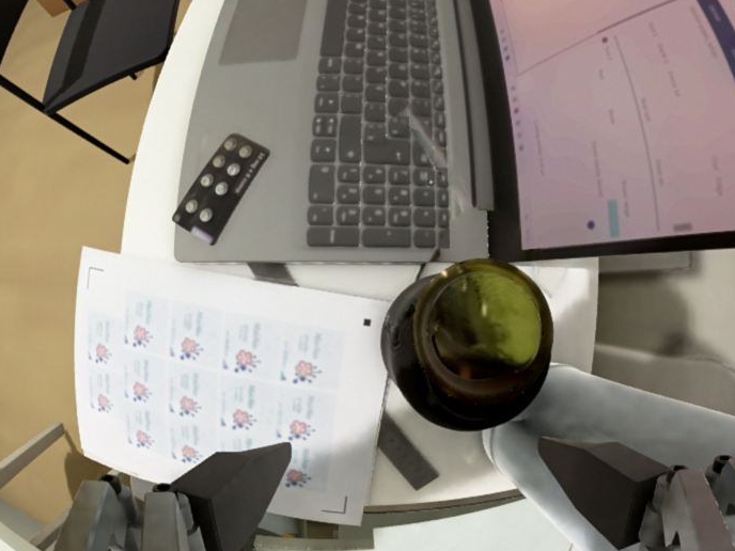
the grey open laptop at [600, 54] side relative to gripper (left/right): Right.
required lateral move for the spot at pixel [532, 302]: Right.
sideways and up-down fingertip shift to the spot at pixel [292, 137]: Left: 0.087 meters, up: 0.186 meters.
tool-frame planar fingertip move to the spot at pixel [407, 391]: Left: 0.001 meters, up: 0.009 meters.
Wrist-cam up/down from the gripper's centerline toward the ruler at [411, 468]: Down.
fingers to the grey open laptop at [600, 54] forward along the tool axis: 0.013 meters.
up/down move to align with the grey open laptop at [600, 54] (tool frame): Up: 0.214 meters.
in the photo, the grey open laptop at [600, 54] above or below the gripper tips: Above.
